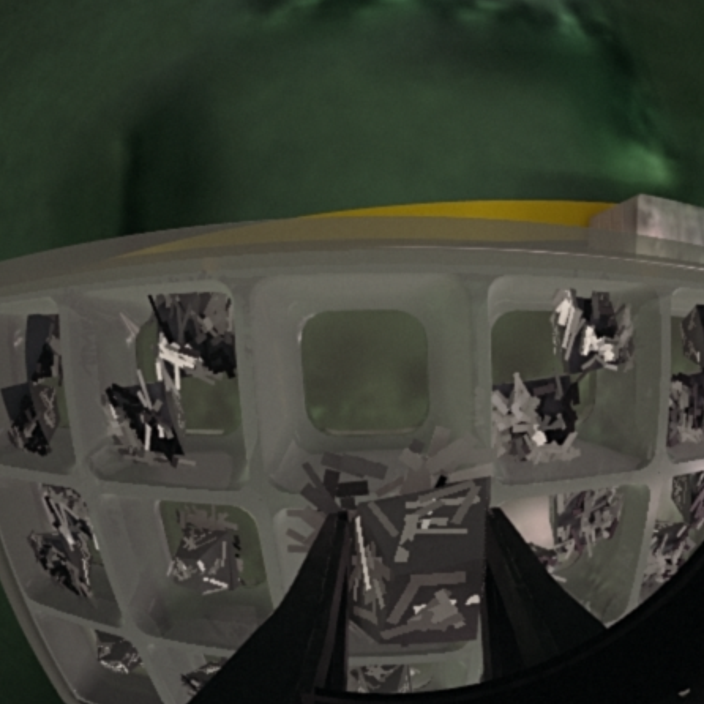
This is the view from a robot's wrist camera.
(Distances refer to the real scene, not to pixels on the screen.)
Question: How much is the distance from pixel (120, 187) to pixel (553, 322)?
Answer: About 36.4 in

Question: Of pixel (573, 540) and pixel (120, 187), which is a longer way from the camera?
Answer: Pixel (120, 187)

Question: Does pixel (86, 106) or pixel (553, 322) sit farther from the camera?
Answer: Pixel (86, 106)

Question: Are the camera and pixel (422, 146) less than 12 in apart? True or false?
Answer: False

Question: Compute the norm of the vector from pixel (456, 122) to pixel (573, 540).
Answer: About 31.8 in

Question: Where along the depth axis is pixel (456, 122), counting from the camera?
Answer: About 29.4 in

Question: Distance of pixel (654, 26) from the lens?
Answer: About 27.2 in

